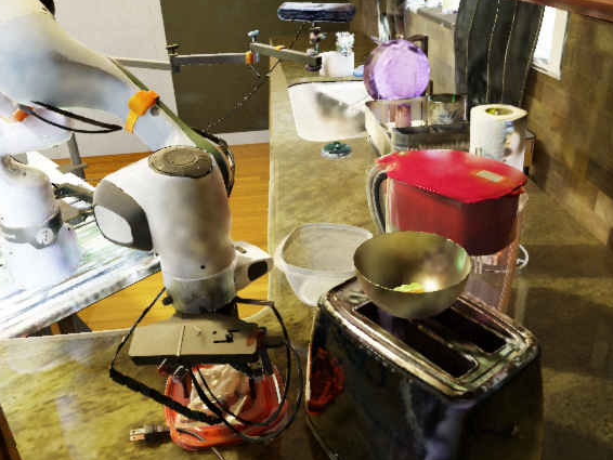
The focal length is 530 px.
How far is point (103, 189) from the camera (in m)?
0.61
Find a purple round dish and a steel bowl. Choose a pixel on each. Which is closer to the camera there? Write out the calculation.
Purple round dish: pixel (393, 53), depth ≈ 150.3 cm
Steel bowl: pixel (444, 266), depth ≈ 59.8 cm
Comparison: 59.8 < 150.3
Closer: steel bowl
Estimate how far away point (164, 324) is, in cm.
58.2
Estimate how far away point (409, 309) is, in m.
0.52
